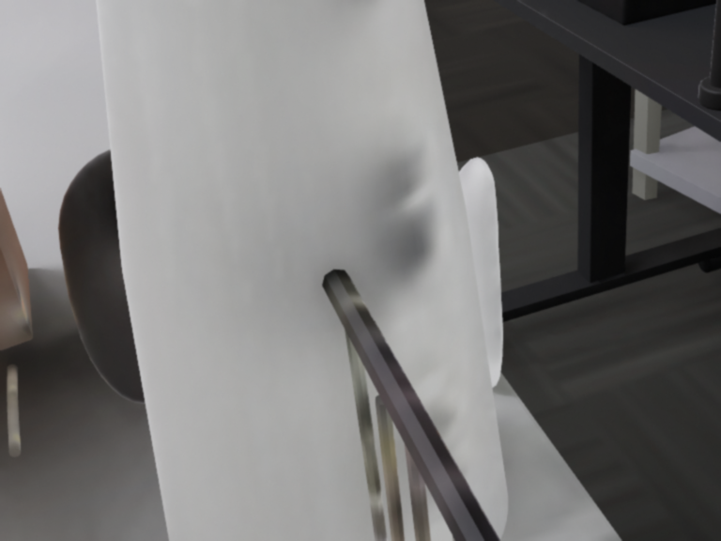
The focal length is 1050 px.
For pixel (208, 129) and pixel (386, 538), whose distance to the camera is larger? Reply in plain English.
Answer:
Pixel (386, 538) is further.
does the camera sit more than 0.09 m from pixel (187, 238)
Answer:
Yes.
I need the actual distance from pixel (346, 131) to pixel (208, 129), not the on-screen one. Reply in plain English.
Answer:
0.026 m
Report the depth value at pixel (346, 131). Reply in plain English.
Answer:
The depth is 0.199 m.
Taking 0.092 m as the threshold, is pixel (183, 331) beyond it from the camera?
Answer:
Yes.
